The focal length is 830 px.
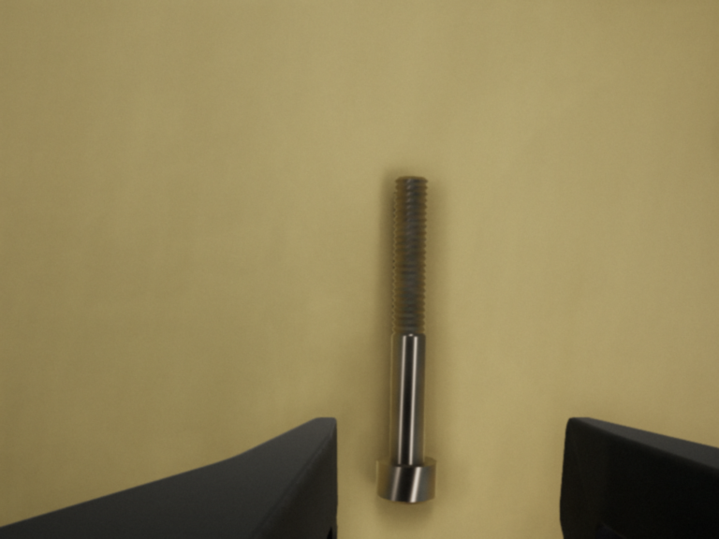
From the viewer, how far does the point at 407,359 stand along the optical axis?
0.12 meters

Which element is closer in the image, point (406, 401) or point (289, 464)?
point (289, 464)

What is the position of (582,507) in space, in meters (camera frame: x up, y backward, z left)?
(-0.027, -0.093, -0.025)

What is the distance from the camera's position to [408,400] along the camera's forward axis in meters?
0.12

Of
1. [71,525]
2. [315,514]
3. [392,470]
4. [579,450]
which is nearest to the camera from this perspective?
[71,525]

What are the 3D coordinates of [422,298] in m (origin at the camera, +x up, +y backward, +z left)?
(-0.004, -0.126, -0.010)

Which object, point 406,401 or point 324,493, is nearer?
point 324,493

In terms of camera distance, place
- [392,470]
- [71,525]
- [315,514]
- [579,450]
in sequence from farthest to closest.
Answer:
[392,470]
[579,450]
[315,514]
[71,525]

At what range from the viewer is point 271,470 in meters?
0.06

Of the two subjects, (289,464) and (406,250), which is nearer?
(289,464)

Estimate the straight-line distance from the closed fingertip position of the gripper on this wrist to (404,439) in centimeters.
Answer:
2.4

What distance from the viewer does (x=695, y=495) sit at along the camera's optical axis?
6.4 cm

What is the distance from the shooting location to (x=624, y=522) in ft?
0.26

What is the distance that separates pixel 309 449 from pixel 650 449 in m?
0.03

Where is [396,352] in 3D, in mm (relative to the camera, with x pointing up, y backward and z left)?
(-13, -126, -6)

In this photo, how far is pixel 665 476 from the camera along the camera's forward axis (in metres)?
0.07

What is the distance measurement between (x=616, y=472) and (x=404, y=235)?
55 mm

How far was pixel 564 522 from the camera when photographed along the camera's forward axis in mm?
101

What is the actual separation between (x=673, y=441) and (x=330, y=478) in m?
0.03

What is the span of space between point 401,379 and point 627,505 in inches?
2.03

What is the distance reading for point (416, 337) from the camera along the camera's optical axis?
0.412 feet

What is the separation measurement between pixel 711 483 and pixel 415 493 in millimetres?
67

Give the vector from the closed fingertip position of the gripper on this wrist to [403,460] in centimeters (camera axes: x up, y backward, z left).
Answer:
(-0.5, -2.4, 0.5)

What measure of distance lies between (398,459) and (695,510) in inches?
2.58

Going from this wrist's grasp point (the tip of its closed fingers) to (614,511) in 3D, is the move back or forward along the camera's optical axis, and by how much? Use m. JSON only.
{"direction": "back", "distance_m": 0.020}

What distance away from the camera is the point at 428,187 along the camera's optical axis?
0.420 feet
